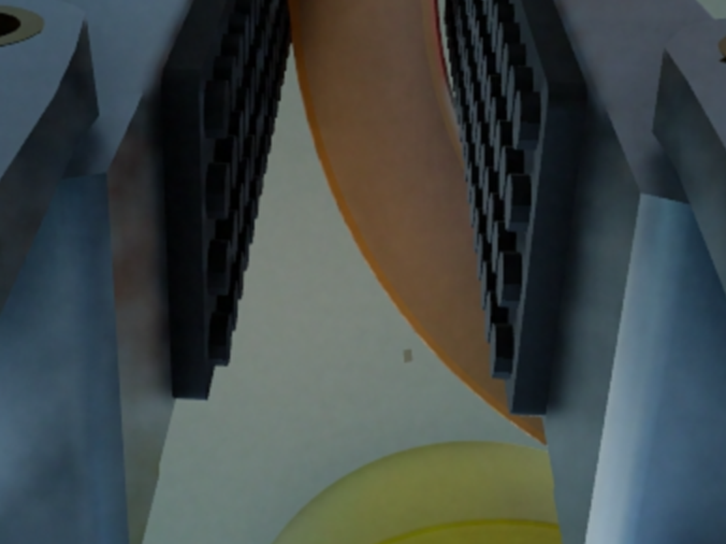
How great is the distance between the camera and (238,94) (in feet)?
0.262

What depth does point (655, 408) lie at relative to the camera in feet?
0.182

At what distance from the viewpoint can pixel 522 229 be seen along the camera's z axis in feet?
0.231

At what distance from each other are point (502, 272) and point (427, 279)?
4.5 centimetres

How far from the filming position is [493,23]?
0.083 metres

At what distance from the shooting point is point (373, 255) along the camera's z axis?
117mm

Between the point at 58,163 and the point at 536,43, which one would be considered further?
the point at 536,43

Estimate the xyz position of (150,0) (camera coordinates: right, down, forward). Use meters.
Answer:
(-0.012, -0.015, 0.072)

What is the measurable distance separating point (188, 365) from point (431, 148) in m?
0.049

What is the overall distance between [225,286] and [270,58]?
0.033m

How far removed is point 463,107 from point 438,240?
0.62 inches

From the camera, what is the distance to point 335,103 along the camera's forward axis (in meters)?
0.115

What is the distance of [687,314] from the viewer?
53 millimetres

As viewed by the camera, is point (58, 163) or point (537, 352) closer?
point (58, 163)

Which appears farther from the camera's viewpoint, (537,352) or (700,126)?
(537,352)

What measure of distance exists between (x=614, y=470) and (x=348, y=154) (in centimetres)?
6.2

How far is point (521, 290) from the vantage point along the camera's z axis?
0.072 meters

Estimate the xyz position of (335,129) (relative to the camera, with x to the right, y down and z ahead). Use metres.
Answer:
(-0.002, -0.013, 0.115)

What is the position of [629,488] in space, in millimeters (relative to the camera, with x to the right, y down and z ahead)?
(12, 10, 58)

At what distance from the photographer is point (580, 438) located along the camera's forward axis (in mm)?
62
